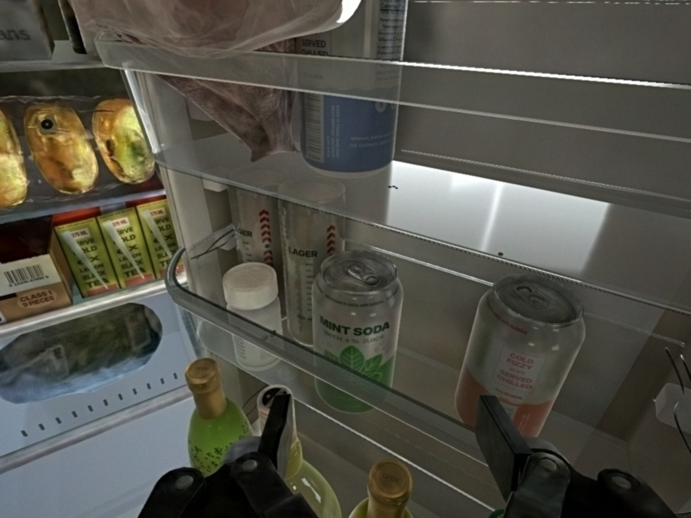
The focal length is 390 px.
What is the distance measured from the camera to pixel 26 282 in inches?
22.38

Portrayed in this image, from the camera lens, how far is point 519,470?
0.130 metres

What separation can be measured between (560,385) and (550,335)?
0.050 metres

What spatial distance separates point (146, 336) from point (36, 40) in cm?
47.8

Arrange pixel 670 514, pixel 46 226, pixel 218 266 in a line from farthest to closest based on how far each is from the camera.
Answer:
pixel 46 226 → pixel 218 266 → pixel 670 514

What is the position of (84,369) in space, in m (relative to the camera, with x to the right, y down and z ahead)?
(-0.434, 0.184, 0.642)

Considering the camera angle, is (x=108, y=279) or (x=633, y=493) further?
(x=108, y=279)

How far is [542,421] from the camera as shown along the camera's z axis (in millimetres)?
273

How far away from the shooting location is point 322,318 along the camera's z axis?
0.869 ft

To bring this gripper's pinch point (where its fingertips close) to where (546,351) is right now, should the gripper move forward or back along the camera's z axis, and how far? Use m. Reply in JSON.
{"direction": "forward", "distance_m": 0.053}

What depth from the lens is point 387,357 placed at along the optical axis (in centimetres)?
28.3

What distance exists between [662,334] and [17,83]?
1.055m

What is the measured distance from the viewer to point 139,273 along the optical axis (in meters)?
0.663

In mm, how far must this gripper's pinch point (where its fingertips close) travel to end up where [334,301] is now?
89

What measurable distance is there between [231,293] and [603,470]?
25.3 centimetres

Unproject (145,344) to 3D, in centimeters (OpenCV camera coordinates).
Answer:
(-36.4, 15.5, 70.3)

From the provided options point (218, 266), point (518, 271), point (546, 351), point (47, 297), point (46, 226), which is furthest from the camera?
point (46, 226)

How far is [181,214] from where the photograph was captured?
0.342m

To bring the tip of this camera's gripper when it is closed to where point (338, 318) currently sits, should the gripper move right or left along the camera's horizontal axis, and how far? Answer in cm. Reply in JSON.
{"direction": "left", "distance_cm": 2.1}

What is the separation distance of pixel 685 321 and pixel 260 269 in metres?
0.301

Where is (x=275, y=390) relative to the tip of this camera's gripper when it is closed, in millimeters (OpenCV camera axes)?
(-72, 39, 132)

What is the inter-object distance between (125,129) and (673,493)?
615 mm

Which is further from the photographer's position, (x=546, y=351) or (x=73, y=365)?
(x=73, y=365)

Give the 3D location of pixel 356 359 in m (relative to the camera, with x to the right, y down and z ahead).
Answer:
(0.008, 0.071, 0.271)

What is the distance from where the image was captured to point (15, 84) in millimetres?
749

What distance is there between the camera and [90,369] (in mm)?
646

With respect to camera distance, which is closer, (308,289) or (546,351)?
(546,351)
